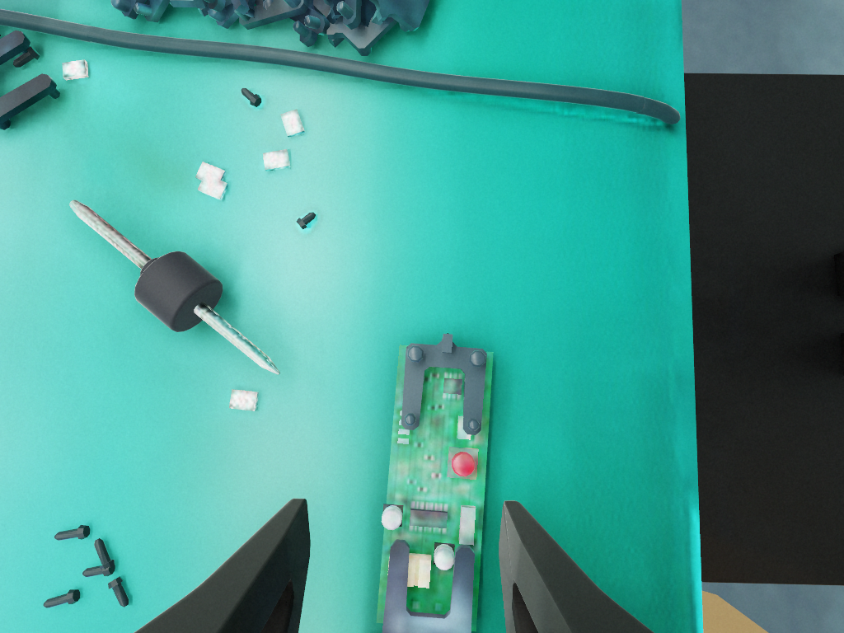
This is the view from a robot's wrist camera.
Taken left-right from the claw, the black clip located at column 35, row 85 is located 11.1 centimetres left.
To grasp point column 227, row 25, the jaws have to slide left.
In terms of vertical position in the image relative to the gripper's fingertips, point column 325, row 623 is further down.
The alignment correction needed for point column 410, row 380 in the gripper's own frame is 0.0 centimetres right and 0.8 centimetres up.
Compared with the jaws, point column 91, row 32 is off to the left.
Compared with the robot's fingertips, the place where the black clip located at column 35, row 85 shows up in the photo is higher.
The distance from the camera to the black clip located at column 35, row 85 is 15.6 centimetres.
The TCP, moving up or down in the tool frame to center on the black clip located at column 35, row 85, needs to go 8.3 centimetres up.
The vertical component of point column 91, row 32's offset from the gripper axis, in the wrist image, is 9.7 centimetres up.
